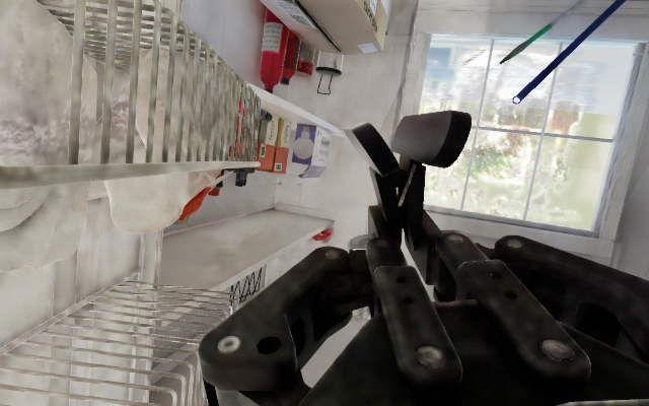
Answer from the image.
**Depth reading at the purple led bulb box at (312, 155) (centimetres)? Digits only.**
115.8

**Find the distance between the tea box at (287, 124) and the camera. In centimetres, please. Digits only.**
108.9

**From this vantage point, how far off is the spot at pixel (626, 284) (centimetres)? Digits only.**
9.6

